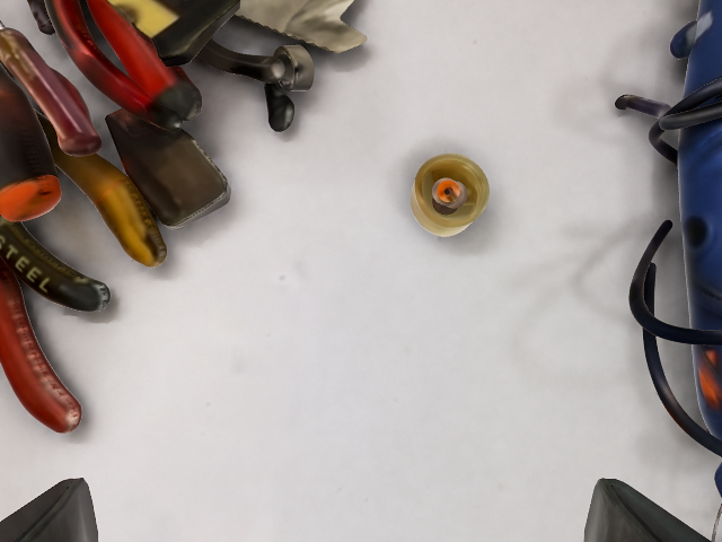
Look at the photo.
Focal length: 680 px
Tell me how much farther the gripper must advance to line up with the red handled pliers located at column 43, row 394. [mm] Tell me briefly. About 148 mm, forward only.
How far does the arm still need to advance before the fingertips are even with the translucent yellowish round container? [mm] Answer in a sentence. That'd be 193 mm.
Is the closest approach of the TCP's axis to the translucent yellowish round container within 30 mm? nope
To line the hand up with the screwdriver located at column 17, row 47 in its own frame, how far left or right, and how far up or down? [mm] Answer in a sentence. The alignment correction needed for the screwdriver located at column 17, row 47 in the gripper frame is 121 mm to the left and 40 mm up.
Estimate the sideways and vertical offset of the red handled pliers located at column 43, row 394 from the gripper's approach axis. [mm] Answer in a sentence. To center the red handled pliers located at column 43, row 394 on the tool axis, the gripper moves 116 mm to the left and 82 mm down.
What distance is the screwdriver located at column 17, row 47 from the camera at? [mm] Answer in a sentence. The screwdriver located at column 17, row 47 sits about 255 mm away.
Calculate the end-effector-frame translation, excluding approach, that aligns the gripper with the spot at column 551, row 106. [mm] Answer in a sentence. I'd say 93 mm to the right and 11 mm up.
